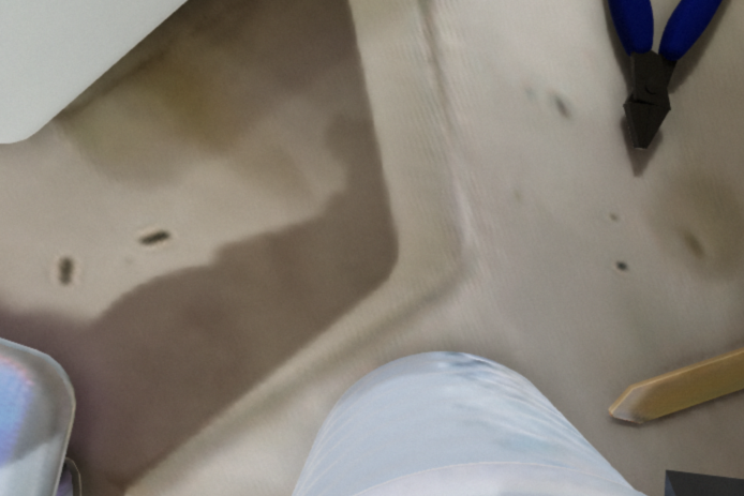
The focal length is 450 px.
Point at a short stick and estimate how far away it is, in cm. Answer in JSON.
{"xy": [676, 394], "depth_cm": 13.2}
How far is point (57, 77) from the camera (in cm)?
11.2
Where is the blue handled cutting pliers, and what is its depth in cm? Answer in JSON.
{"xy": [658, 72], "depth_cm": 12.1}
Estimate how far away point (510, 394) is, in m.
0.104
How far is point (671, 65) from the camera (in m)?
0.122
